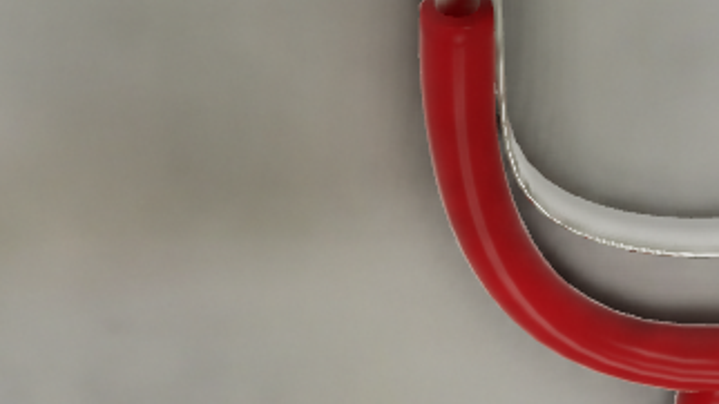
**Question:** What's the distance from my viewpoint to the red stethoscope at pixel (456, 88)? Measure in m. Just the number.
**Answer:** 0.231

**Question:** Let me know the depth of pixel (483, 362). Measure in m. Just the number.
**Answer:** 0.270

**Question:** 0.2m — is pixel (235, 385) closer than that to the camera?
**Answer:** No

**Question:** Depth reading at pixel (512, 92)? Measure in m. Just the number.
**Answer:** 0.242

